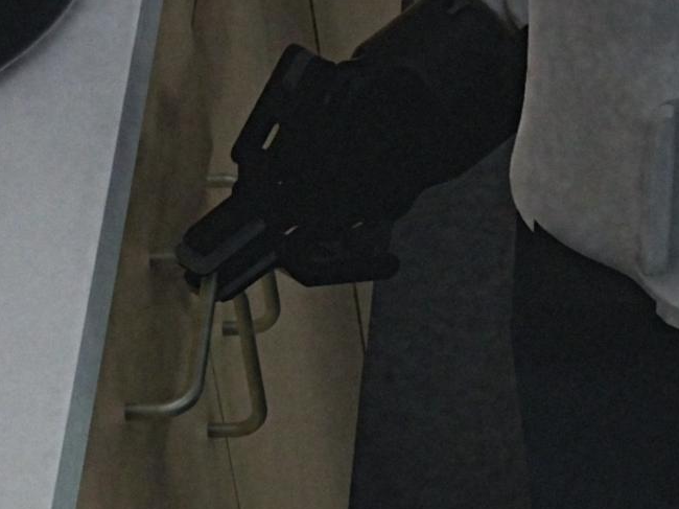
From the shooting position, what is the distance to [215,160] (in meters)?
2.222

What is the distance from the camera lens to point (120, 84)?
5.965 ft

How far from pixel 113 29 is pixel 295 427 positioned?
25.66 inches

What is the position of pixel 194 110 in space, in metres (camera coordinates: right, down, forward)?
(-0.068, -0.068, 2.042)

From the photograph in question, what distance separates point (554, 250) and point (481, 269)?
143.6cm

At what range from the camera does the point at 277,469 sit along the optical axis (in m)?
2.391

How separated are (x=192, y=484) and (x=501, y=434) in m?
0.803

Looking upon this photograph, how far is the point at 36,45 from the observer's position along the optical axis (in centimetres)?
184.6

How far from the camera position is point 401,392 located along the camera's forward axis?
9.632 ft

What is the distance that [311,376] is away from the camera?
2542 millimetres

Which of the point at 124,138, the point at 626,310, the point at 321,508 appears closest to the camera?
the point at 626,310

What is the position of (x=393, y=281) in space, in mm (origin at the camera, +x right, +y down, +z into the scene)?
(38, 19, 3024)

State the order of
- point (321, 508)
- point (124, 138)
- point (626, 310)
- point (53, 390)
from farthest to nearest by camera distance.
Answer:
point (321, 508) → point (124, 138) → point (53, 390) → point (626, 310)

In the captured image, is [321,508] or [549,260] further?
[321,508]

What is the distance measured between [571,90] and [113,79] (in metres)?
0.323

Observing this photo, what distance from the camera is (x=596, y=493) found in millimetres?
1646

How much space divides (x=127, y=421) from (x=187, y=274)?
9.5cm

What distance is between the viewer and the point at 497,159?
3112mm

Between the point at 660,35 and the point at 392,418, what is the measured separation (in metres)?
1.416

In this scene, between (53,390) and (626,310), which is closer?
(626,310)

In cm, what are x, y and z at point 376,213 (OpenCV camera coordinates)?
(1.7, -1.8, 194.2)

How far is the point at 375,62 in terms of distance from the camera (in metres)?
1.918

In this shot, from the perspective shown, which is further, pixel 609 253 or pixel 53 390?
pixel 53 390
